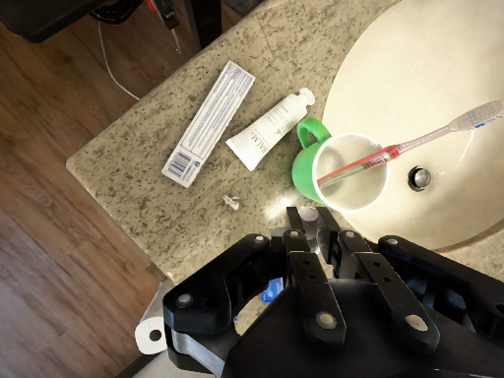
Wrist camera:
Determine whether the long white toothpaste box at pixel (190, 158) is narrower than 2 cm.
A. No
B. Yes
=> A
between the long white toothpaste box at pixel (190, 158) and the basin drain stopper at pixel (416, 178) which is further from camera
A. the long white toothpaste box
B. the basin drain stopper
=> B
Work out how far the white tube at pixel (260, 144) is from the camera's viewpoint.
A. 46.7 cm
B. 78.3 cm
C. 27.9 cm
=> C
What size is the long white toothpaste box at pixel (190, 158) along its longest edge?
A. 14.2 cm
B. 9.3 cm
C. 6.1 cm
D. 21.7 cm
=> A
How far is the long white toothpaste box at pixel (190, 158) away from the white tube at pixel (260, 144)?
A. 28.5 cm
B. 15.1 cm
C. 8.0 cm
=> C
